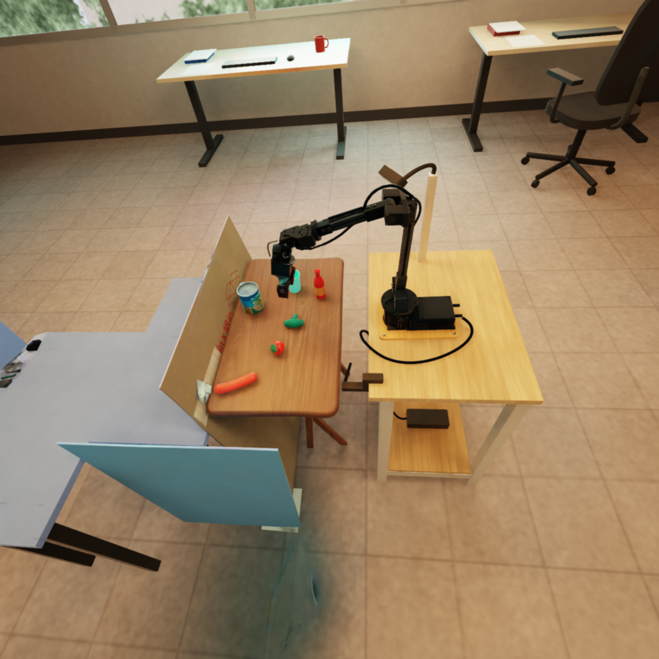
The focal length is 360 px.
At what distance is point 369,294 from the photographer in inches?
45.20

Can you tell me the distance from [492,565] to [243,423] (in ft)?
3.210

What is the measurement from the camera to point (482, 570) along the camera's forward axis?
48.50 inches

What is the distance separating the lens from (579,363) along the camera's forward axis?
1.715m

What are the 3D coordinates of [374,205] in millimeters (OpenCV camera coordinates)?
(97, -270, 787)

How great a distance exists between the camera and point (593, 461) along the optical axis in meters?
1.426

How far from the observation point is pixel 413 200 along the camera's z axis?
2.569 feet

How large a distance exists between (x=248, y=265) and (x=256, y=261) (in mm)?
32

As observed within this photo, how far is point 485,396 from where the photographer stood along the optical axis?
34.90 inches

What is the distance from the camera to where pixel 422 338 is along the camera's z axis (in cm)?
100.8

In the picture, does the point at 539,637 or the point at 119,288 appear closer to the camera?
the point at 539,637

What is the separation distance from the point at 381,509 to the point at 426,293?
0.843 m

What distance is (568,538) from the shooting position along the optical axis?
127.0cm

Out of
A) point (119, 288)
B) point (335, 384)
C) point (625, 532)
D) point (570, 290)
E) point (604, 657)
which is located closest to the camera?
point (335, 384)

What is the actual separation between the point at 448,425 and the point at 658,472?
2.670 ft

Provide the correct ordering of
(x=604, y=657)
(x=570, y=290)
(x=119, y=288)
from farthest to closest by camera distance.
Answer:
(x=119, y=288), (x=570, y=290), (x=604, y=657)

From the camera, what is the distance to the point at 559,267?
2140 millimetres

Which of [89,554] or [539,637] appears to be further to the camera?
[89,554]

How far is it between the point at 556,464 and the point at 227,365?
1327mm

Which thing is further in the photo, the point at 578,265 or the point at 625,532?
the point at 578,265

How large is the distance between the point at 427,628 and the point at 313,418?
0.749 metres

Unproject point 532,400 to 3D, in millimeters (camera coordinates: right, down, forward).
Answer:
(486, 171, 870)

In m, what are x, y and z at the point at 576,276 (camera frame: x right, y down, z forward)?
(1.422, -0.306, 2.082)
